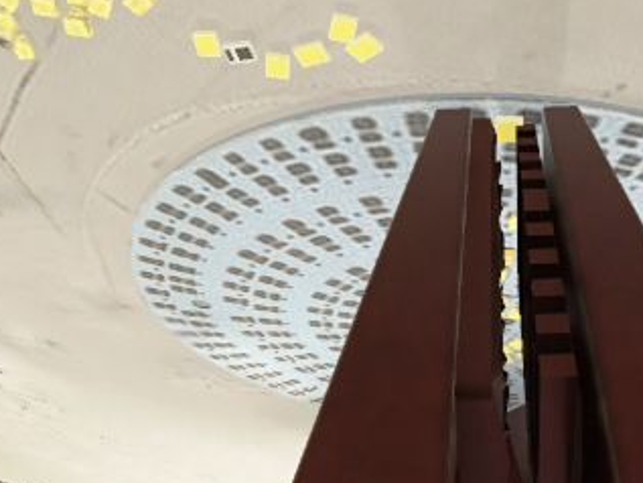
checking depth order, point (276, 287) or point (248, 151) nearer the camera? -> point (248, 151)
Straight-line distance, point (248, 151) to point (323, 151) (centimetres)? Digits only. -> 1
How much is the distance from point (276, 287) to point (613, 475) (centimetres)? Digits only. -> 11
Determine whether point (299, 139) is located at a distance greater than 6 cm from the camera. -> yes
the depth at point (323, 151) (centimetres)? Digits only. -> 9
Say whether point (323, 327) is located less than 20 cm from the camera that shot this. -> yes
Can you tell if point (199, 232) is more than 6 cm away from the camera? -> yes
